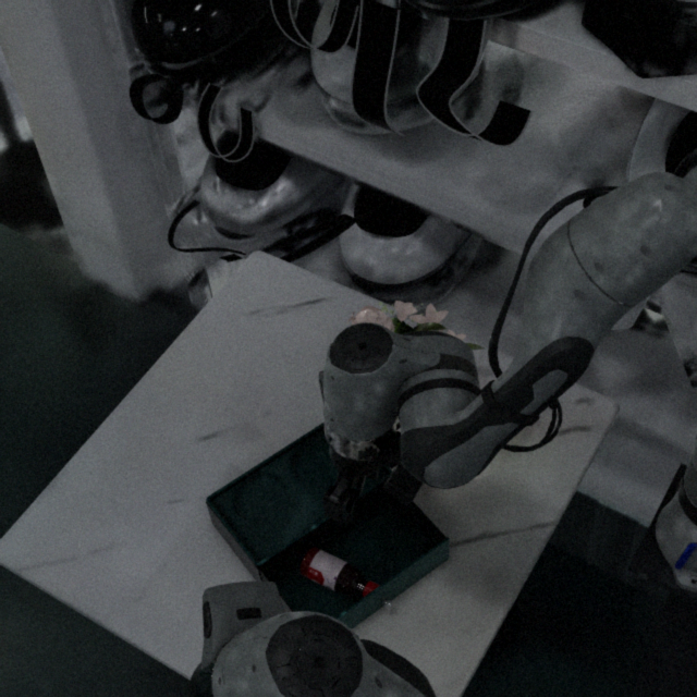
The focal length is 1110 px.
Q1. Is the gap between the camera and the small bottle located at x=342, y=579 smaller than 0.8m? True or false?
A1. False.

Q2. Quick one: depth of the pink artificial flowers located at x=367, y=317 (m)?
A2. 1.68

Q3. Estimate depth: the point at x=217, y=630. In m, please.
A3. 0.93

Q4. In terms of depth, which comes first from the camera: the point at x=426, y=245 or the point at x=696, y=655?
A4. point at x=696, y=655

Q5. How far is it from the small bottle located at x=342, y=579 over to the point at x=274, y=477 (m)?
A5. 0.19

